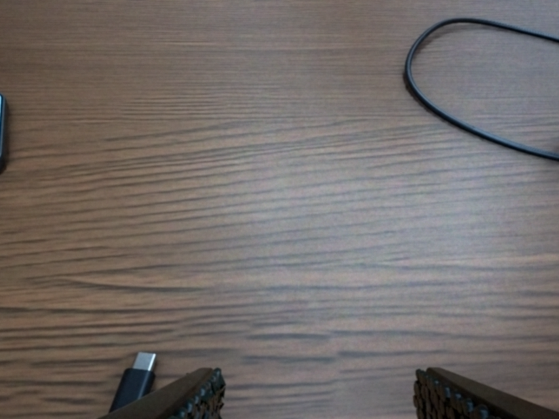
Guess how far point <92, 62> is from the lens.

34.9 cm

Seen from the camera, which is farther off, point <348, 53> or point <293, 352>?

point <348, 53>

Camera-to-point <223, 368> range?

18.7 cm

Distance from camera to point <234, 143>: does it exceed 20 cm? Return a boolean.

true

Taking 10 cm as the threshold, is point <189, 75> beyond it from the camera? Return a boolean.

true

Straight-line distance, point <223, 368> to point <189, 75>?

22.5 cm

Estimate, in the real 3D scene, the distance from point <348, 53> to point <413, 63>.

5.1 cm

